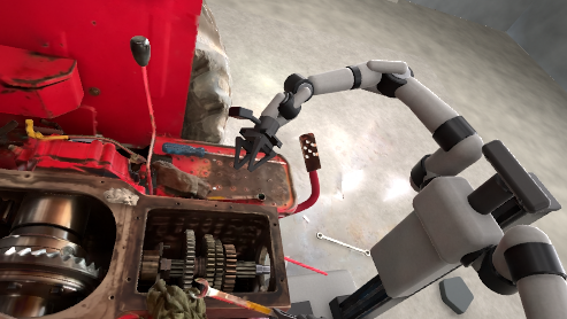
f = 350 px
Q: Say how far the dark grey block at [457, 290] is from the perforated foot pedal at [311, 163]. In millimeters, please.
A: 1600 millimeters
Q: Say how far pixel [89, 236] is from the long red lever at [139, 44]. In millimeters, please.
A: 634 millimeters
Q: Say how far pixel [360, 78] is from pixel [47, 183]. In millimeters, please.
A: 811 millimeters
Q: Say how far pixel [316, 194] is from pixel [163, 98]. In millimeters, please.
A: 565 millimeters
